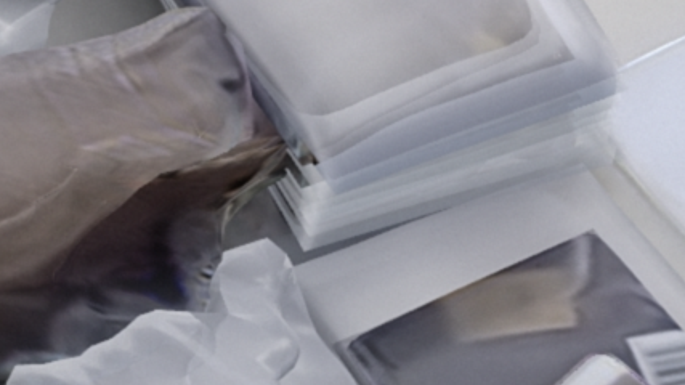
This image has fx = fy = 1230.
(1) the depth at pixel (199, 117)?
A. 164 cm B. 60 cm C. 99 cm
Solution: B.
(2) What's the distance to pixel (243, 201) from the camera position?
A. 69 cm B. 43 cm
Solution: A.
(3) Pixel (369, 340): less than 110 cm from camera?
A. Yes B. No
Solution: A.
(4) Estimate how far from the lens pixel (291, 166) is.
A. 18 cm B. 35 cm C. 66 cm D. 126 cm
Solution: C.
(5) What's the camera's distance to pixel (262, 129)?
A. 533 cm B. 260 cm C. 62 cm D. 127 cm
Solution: C.
